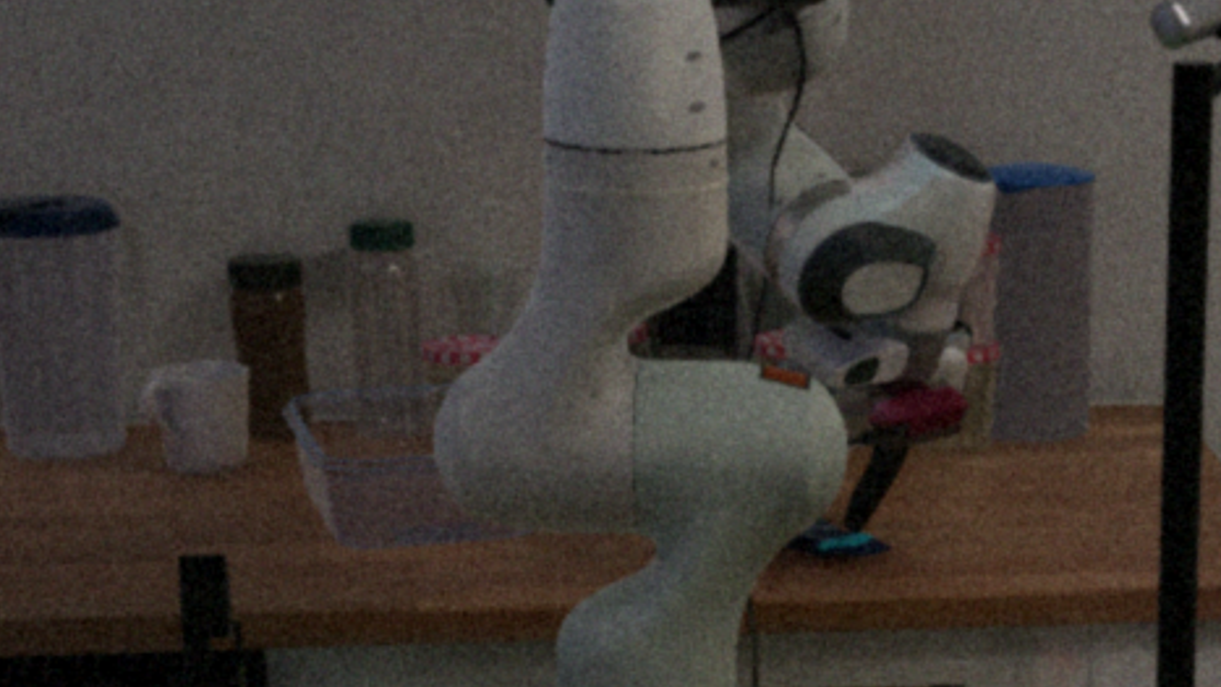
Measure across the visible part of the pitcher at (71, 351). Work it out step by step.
Actual size ≈ 20.0 cm
Edge pixels: (58, 237), (84, 459)
Size in pixels = √((84 - 58)² + (459 - 237)²) = 224 px
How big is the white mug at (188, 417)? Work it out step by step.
Actual size ≈ 8.9 cm
Edge pixels: (146, 417), (248, 417)
Size in pixels = 248 - 146 = 102 px
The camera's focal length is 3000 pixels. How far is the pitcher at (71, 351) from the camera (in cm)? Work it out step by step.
Distance from the camera = focal length · actual size / size in pixels = 3000 · 20.0 / 224 = 267.9 cm
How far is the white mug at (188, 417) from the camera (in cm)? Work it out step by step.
Distance from the camera = focal length · actual size / size in pixels = 3000 · 8.9 / 102 = 261.8 cm
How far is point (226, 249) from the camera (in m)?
2.784
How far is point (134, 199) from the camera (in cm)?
275.9
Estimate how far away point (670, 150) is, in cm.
177.1
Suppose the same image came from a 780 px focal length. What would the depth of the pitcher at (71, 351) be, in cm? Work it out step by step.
Distance from the camera = focal length · actual size / size in pixels = 780 · 20.0 / 224 = 69.6 cm
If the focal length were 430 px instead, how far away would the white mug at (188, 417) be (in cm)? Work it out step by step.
Distance from the camera = focal length · actual size / size in pixels = 430 · 8.9 / 102 = 37.5 cm
